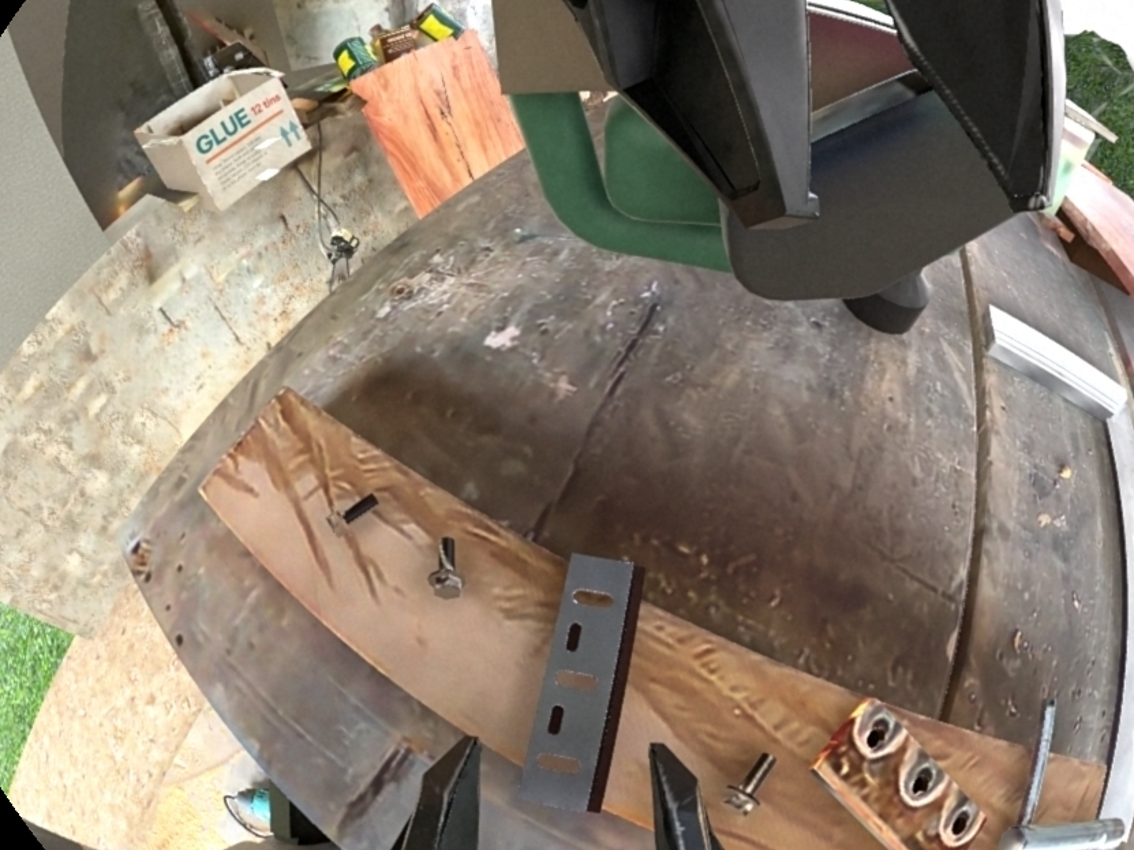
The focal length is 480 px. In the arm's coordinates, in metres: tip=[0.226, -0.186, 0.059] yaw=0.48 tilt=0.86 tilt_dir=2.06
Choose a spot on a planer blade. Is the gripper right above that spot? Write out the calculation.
Planer blade: pixel (565, 716)
Going straight down, the gripper lands at: (566, 747)
Gap right in the image ≈ 0.000 m
Gap up in the image ≈ 0.009 m
Image right, in the arm's axes = (cos(yaw), sin(yaw)) = (cos(0.48), sin(0.48)) = (0.887, 0.462)
Image up, in the arm's axes = (-sin(yaw), cos(yaw)) = (-0.462, 0.887)
Move = gap right × image right + gap up × image up = 0.000 × (0.887, 0.462) + 0.009 × (-0.462, 0.887) = (-0.004, 0.008) m
Goal = tip + move = (0.226, -0.186) + (-0.004, 0.008) = (0.222, -0.178) m
Distance to move = √((-0.004)² + 0.008²) = 0.009 m
Lined up (within 0.02 m)? 0.009 < 0.02, so yes
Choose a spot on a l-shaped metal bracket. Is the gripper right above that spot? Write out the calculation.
L-shaped metal bracket: pixel (1014, 334)
Going straight down, the gripper lands at: (566, 747)
Gap right in the image ≈ 0.282 m
Gap up in the image ≈ 0.181 m
Image right, in the arm's axes = (cos(yaw), sin(yaw)) = (cos(0.48), sin(0.48)) = (0.887, 0.462)
Image up, in the arm's axes = (-sin(yaw), cos(yaw)) = (-0.462, 0.887)
Move = gap right × image right + gap up × image up = 0.282 × (0.887, 0.462) + 0.181 × (-0.462, 0.887) = (0.167, 0.291) m
Goal = tip + move = (0.226, -0.186) + (0.167, 0.291) = (0.393, 0.105) m
Distance to move = √(0.167² + 0.291²) = 0.336 m
Lined up (within 0.02 m)? 0.336 ≥ 0.02, so no
